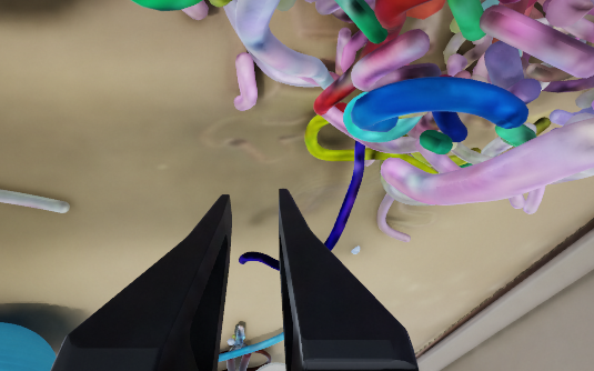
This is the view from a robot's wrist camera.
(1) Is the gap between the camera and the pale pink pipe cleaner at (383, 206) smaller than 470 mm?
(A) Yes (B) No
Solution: (A) Yes
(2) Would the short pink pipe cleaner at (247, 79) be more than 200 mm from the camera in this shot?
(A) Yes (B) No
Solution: (B) No
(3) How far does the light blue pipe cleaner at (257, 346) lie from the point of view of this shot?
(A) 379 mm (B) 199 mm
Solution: (A) 379 mm
